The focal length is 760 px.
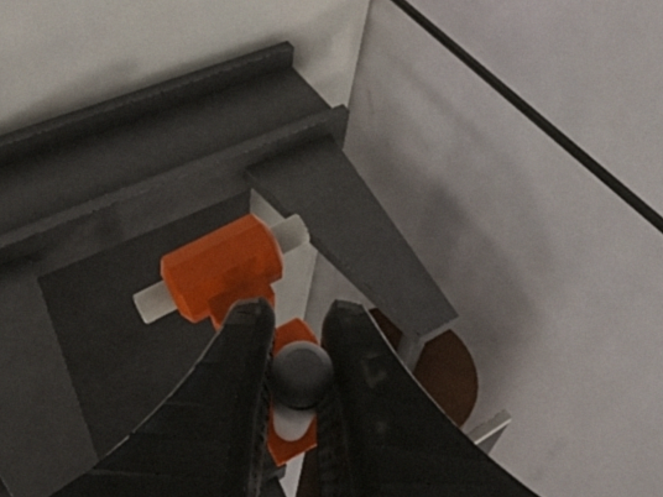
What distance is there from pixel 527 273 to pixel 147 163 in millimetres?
158

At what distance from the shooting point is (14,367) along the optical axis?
0.22 m

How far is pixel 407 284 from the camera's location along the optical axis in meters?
0.25

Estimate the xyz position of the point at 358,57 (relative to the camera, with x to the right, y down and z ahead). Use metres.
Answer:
(0.012, -0.090, 0.353)

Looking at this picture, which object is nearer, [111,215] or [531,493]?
[531,493]

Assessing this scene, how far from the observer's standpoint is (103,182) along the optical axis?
0.26m

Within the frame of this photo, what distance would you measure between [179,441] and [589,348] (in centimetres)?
25.2

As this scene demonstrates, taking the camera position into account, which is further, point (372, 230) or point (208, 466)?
point (372, 230)

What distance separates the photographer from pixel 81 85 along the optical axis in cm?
26.6

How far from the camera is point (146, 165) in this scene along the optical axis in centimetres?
27.1

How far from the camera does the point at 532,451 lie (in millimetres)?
361

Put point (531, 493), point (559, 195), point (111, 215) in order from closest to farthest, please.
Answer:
point (531, 493) → point (111, 215) → point (559, 195)

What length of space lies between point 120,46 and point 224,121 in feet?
0.16

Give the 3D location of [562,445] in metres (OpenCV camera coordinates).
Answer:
(0.099, 0.085, 0.341)

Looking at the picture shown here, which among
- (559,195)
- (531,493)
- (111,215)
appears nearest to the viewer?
(531,493)

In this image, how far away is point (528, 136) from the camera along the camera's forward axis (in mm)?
285

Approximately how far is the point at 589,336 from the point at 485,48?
0.12 m

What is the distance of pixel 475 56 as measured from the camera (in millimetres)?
290

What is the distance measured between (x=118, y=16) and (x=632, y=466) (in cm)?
25.8

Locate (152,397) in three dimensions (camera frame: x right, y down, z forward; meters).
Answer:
(-0.106, 0.087, 0.450)

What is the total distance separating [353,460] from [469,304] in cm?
28.4

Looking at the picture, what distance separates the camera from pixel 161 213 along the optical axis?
0.27 metres
